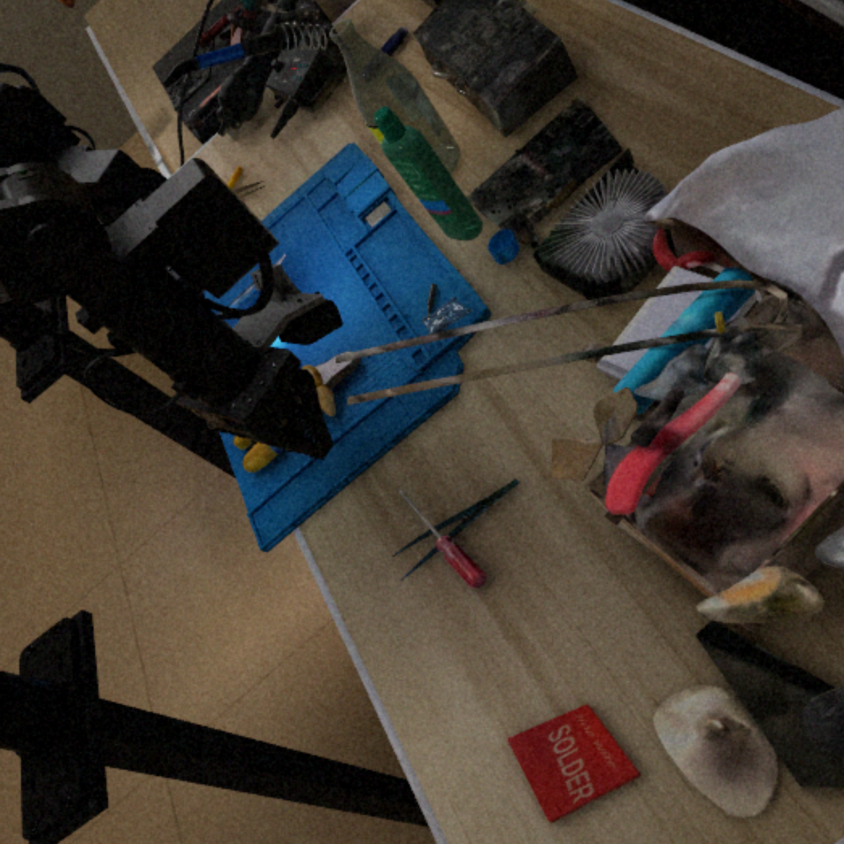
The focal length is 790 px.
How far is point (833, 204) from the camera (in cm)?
49.6
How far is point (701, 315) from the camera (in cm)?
55.1
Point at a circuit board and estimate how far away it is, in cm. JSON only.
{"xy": [572, 158], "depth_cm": 75.5}
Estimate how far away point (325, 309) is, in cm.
62.8
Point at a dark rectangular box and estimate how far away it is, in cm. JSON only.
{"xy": [468, 39], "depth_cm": 87.3}
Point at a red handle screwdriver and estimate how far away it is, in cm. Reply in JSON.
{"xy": [462, 562], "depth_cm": 59.6}
